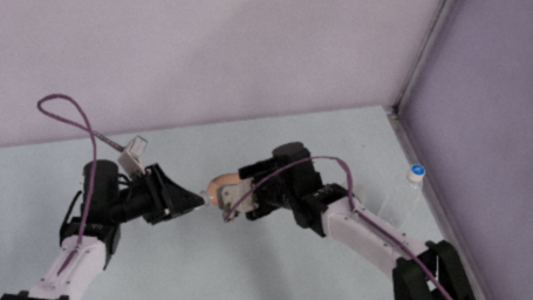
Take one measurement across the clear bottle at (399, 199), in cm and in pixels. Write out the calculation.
Actual span ≈ 6.5 cm
Edge pixels: (385, 194), (415, 206)
Span in the image = √((415 - 385)² + (206 - 194)²) = 32 px
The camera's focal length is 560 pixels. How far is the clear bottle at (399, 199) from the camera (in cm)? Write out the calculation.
Depth = focal length · actual span / span in the image = 560 · 6.5 / 32 = 113.8 cm
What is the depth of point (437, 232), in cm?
126.7
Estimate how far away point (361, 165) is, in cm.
136.3
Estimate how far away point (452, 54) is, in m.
1.248
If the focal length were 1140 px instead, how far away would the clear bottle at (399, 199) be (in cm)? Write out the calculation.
Depth = focal length · actual span / span in the image = 1140 · 6.5 / 32 = 231.6 cm
